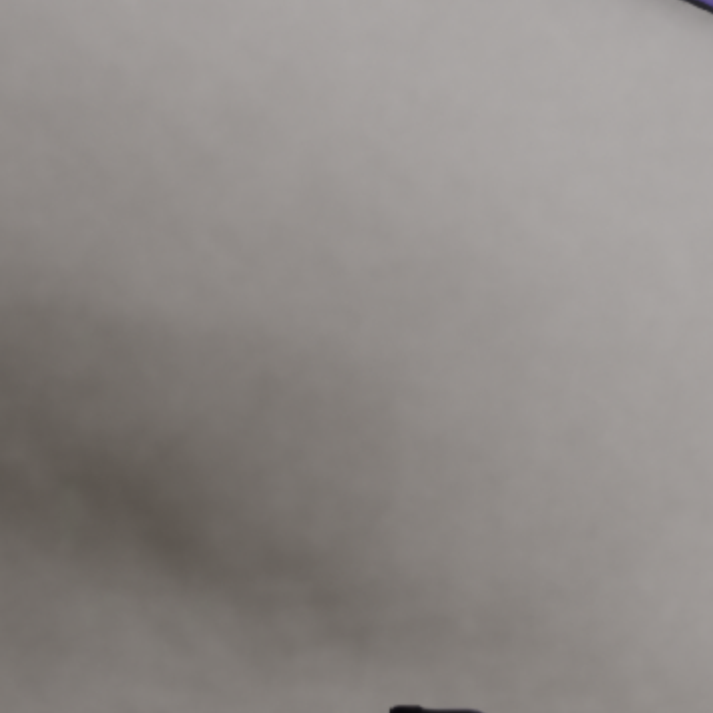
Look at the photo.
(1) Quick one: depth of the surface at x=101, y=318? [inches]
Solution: ~6.8 inches
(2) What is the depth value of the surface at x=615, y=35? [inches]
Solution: ~6.3 inches
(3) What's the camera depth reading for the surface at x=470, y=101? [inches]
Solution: ~6.4 inches
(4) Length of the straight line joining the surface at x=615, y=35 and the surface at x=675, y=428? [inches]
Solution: ~1.8 inches
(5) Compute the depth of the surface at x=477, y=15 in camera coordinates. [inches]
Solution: ~6.3 inches
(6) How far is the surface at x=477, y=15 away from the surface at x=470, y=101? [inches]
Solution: ~0.3 inches
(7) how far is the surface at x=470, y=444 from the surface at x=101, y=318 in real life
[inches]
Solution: ~1.7 inches
